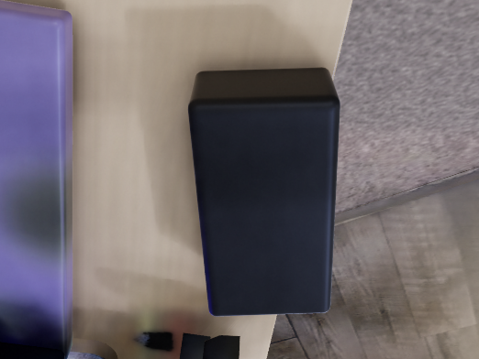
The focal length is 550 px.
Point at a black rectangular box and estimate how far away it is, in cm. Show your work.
Pixel: (273, 215)
Edges: (196, 194), (336, 189)
Size in the image = √((336 − 196)² + (194 − 189)²) = 140 px
Real size ≈ 7.4 cm
Distance from the camera = focal length × real size / size in the image = 550 × 7.4 / 140 = 29.1 cm
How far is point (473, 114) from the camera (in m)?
1.136
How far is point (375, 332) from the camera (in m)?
1.451
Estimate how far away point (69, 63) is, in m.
0.287
